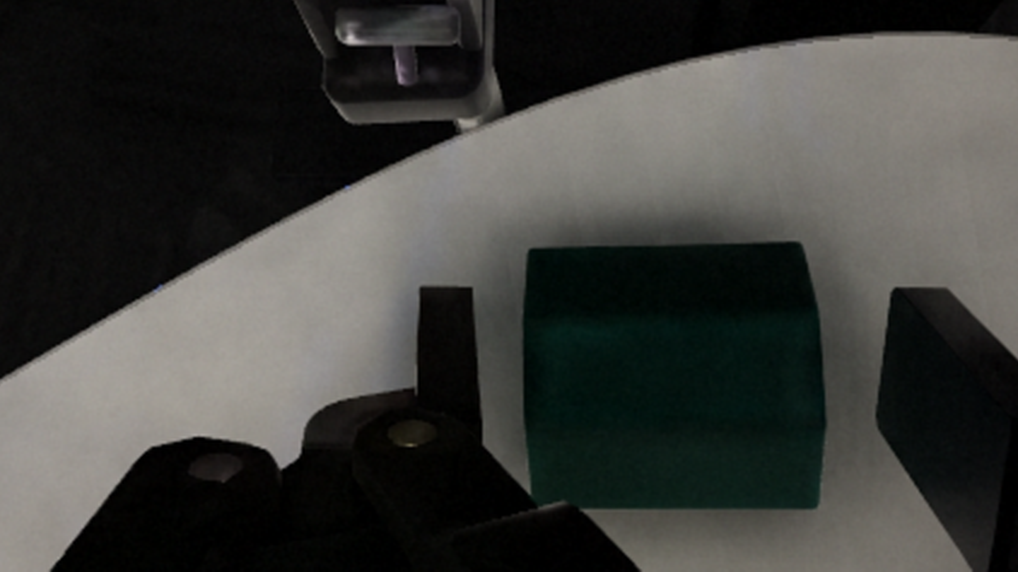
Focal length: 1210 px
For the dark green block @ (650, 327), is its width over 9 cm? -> nope
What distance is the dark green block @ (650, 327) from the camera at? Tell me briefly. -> Roughly 16 cm.
